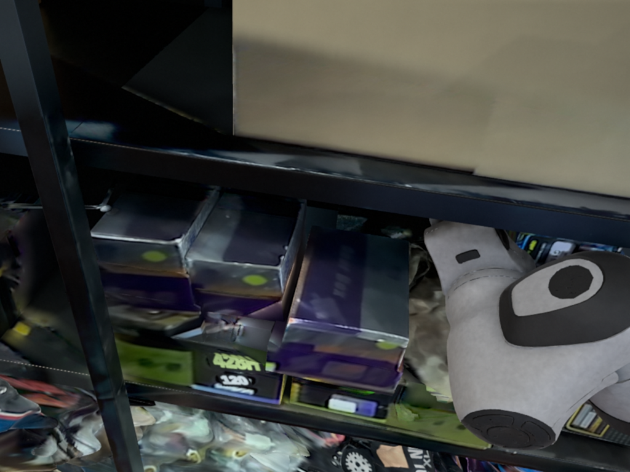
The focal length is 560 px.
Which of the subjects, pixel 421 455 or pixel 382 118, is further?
pixel 421 455

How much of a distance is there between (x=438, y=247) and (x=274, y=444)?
0.45 meters

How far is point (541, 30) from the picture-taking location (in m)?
0.37

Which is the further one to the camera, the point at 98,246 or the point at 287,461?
the point at 287,461

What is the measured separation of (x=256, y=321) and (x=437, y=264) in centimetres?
19.4

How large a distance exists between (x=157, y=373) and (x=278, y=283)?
0.20m

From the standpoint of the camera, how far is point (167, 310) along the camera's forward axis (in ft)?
1.88

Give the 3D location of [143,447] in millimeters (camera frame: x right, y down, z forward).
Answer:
(-262, 325, 855)

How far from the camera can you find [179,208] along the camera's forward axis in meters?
0.57

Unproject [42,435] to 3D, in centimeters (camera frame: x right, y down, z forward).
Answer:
(-36.5, 26.8, 75.0)

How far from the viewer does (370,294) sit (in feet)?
1.82

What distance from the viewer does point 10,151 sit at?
46.4cm

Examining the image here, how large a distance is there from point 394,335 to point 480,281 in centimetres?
9.2

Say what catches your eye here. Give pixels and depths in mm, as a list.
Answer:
- chain carton [231, 370]: 594 mm
- purple box [275, 356]: 554 mm
- bulb carton [239, 260]: 534 mm

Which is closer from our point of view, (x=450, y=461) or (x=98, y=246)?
(x=98, y=246)

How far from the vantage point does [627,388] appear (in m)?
0.42

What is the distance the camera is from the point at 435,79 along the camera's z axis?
404 millimetres

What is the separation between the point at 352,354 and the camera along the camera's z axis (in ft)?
1.76
